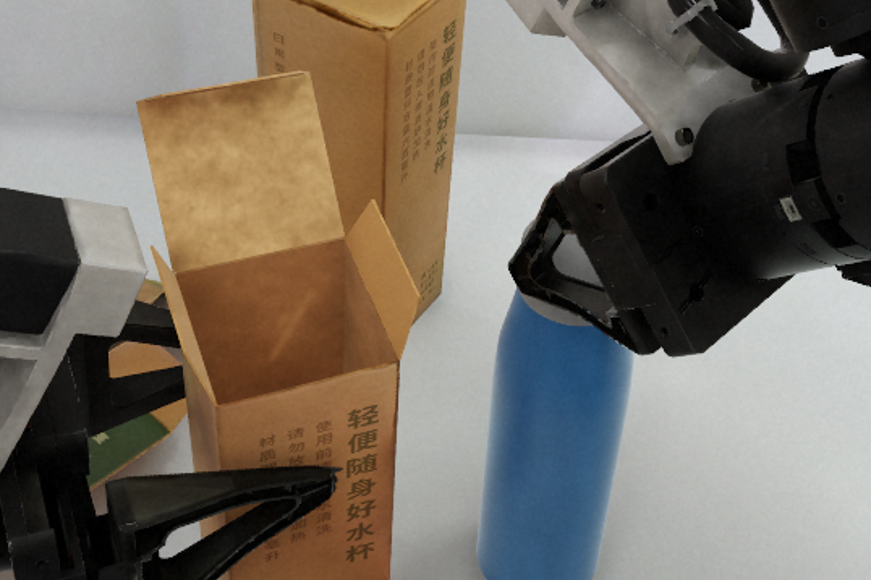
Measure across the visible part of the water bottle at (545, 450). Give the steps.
Real size: about 5.4 cm
Edges: (487, 440), (616, 464)
Apparent size = sqrt((616 - 487)^2 + (464 - 440)^2) = 131 px
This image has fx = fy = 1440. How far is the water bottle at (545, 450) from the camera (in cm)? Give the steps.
Distance = focal length * real size / apparent size = 1440 * 5.4 / 131 = 59.4 cm
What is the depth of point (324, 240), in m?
0.496
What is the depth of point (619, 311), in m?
0.455
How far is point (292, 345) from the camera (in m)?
0.523
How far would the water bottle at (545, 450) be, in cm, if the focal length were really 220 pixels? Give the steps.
Distance = focal length * real size / apparent size = 220 * 5.4 / 131 = 9.1 cm
